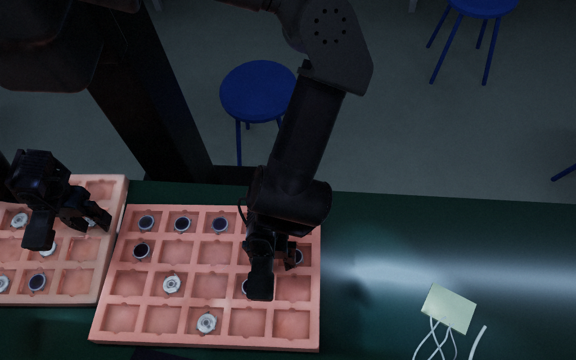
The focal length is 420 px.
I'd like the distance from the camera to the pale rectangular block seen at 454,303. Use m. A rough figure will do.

About 0.9 m from the camera.

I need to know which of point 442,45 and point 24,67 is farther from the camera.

I think point 442,45.

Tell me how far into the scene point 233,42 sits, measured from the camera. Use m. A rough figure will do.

About 2.5 m.

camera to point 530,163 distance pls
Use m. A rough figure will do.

Depth: 1.9 m.

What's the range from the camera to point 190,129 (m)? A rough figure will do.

That's 1.3 m.

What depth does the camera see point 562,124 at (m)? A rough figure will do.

Looks like 2.0 m.

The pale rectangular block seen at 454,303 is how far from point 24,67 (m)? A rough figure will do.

Around 1.0 m.

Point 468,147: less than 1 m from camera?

no

